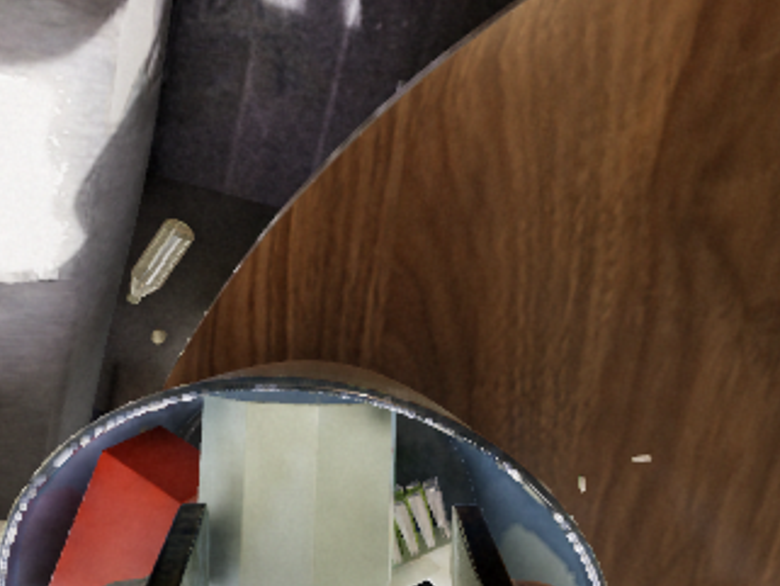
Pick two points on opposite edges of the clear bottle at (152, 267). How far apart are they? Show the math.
Physical size ≈ 20.5 cm
Endpoints: (130, 301), (184, 223)
Apparent size = √((184 − 130)² + (301 − 223)²) = 95 px
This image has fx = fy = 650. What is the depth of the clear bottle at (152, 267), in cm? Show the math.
Depth = focal length × physical size ÷ apparent size = 650 × 20.5 ÷ 95 = 140.3 cm
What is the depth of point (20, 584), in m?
0.194
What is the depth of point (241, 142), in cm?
128.6
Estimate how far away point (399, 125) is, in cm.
19.8
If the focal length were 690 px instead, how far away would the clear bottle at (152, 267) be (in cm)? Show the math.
Depth = focal length × physical size ÷ apparent size = 690 × 20.5 ÷ 95 = 148.9 cm
